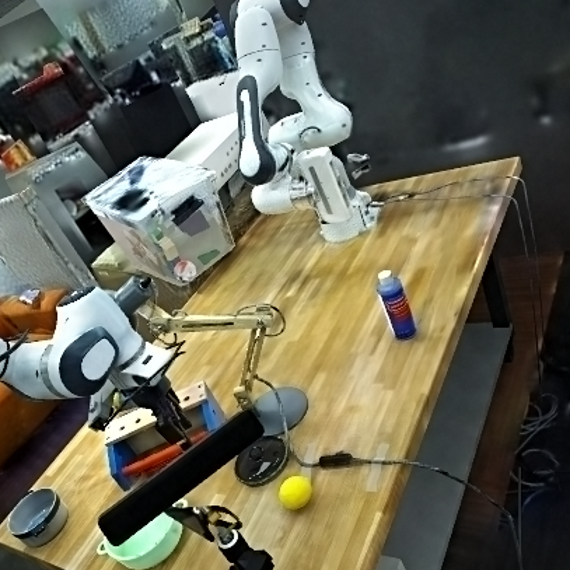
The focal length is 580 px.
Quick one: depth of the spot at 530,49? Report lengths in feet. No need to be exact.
7 ft.
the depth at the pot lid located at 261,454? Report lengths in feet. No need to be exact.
4 ft.
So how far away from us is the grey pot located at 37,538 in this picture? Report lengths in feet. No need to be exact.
4 ft.
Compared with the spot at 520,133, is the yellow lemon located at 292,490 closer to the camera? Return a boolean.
True
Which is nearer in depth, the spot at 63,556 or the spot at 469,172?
The spot at 63,556.
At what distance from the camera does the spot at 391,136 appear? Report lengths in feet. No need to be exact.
9 ft.
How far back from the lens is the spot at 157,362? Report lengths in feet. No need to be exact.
3 ft.
